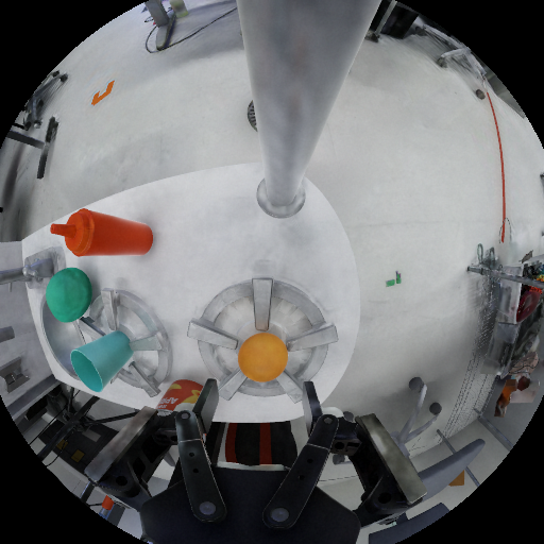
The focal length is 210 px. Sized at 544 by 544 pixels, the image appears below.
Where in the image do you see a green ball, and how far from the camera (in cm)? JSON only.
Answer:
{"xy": [77, 285], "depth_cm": 15.7}

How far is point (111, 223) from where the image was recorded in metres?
0.12

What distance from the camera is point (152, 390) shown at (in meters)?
0.18

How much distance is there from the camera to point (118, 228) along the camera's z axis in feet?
0.42

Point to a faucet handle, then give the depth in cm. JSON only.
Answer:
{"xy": [46, 267], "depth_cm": 16.0}

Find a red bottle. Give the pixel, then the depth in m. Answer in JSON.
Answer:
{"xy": [103, 239], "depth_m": 0.112}

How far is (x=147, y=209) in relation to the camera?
181 millimetres

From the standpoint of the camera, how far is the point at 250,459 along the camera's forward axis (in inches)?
17.64

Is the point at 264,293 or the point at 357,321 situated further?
the point at 357,321

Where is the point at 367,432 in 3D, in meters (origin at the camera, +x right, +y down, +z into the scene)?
(0.047, 0.079, 0.072)

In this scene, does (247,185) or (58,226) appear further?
(247,185)

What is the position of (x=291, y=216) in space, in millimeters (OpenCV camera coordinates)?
(18, -51, 181)

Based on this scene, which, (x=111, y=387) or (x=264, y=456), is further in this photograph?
(x=264, y=456)

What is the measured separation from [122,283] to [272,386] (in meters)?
0.20

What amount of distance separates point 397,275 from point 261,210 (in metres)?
0.65

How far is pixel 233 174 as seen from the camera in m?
0.18

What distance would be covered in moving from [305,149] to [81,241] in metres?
0.14

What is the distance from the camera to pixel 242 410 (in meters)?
0.21

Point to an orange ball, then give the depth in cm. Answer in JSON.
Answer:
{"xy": [255, 353], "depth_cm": 14.9}

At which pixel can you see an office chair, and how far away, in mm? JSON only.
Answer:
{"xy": [415, 383], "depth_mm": 667}

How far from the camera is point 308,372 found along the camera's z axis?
0.633ft

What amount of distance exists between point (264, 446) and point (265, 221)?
677mm

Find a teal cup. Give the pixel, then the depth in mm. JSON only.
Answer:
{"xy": [97, 353], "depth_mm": 133}
